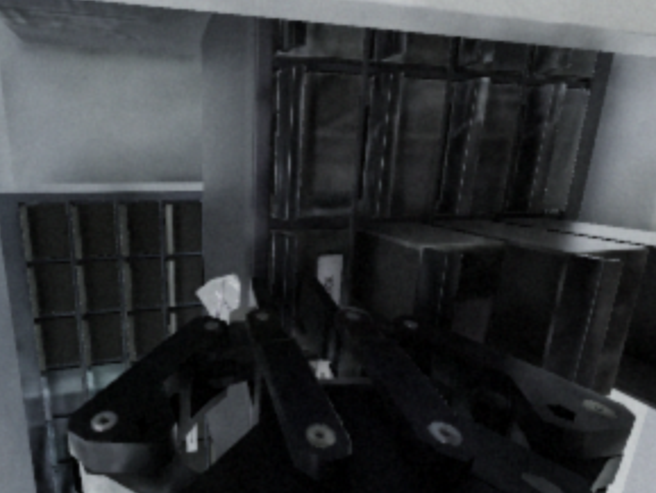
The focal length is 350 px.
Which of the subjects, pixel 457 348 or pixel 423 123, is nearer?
pixel 457 348

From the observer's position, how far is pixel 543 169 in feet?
0.729

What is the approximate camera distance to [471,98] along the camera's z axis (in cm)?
19.3

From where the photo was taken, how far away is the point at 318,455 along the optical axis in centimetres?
6.8

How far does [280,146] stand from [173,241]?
0.232 m

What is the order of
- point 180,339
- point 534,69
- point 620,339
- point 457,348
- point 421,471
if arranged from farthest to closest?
point 534,69, point 620,339, point 457,348, point 180,339, point 421,471

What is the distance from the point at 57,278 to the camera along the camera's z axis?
0.962ft

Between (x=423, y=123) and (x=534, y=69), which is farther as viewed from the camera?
(x=534, y=69)

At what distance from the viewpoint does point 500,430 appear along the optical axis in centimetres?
12.2

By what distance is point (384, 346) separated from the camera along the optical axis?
0.362ft

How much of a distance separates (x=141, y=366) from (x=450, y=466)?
0.073 metres

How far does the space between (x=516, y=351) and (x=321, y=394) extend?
0.541 ft

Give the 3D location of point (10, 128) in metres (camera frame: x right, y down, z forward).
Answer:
(-0.419, -0.155, 0.360)

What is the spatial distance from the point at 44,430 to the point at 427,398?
1.439ft

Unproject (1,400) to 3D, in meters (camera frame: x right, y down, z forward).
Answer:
(-0.379, 0.181, 0.317)

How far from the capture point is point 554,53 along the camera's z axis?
211 mm

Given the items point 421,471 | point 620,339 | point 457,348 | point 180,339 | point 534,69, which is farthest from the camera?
point 534,69

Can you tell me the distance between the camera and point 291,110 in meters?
0.149

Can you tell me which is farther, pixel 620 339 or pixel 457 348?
pixel 620 339

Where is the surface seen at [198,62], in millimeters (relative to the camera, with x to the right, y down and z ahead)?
(-194, -261, 465)

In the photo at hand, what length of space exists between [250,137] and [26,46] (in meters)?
0.448

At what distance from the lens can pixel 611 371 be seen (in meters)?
0.189
